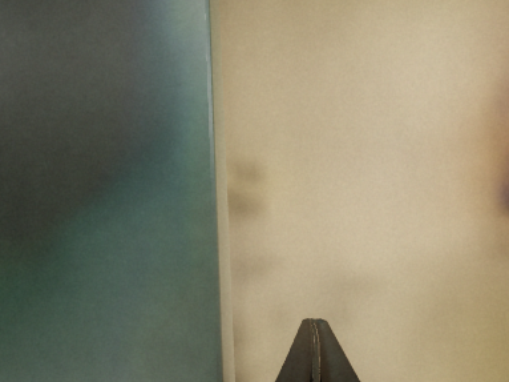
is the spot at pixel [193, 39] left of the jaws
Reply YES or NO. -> YES
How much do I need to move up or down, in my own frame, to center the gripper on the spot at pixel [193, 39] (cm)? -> 7.8 up
